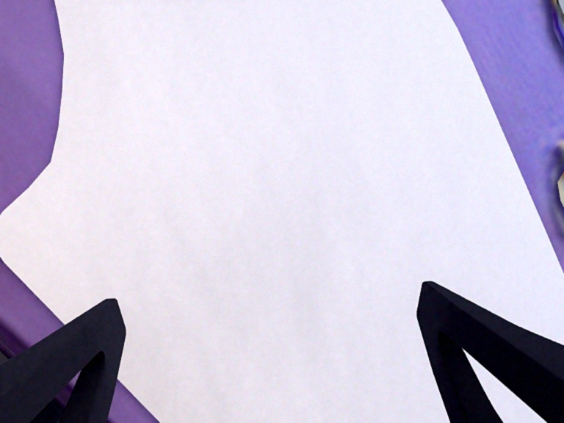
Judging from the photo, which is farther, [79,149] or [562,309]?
[562,309]

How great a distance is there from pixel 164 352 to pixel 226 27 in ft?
0.63

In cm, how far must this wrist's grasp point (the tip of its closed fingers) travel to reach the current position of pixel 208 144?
12.9

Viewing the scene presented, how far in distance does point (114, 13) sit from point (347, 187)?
16.0cm

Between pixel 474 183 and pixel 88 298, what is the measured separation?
0.781ft

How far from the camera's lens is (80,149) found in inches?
8.56

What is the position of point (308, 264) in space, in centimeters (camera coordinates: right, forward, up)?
(1.6, 23.2, -3.1)

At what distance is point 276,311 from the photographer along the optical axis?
9.23 inches

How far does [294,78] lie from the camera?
0.716 ft

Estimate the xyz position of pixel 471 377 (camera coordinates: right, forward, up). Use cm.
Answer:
(4.9, 10.0, -4.3)

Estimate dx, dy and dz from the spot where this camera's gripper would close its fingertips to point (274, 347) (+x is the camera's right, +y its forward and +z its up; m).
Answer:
(-0.002, 0.120, -0.055)

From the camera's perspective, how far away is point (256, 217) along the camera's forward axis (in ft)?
0.74

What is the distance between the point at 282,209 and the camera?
8.94 inches

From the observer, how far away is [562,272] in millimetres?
242

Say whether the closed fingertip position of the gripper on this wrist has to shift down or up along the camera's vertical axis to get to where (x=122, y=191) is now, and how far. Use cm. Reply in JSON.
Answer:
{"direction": "up", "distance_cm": 4.0}

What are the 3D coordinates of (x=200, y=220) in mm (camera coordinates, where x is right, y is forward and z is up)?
(-47, 226, -5)

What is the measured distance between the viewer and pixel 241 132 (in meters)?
0.22

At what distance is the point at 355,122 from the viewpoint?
22.3 centimetres

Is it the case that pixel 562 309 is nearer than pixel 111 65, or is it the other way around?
pixel 111 65

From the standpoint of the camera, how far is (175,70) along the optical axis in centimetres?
21.5

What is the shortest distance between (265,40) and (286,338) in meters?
0.17

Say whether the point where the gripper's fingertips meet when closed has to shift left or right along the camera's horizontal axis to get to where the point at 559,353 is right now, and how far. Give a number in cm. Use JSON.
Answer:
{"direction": "right", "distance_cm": 5.4}

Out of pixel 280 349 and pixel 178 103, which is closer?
pixel 178 103

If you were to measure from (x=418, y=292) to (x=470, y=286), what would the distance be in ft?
0.11

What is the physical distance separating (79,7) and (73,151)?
0.253 feet
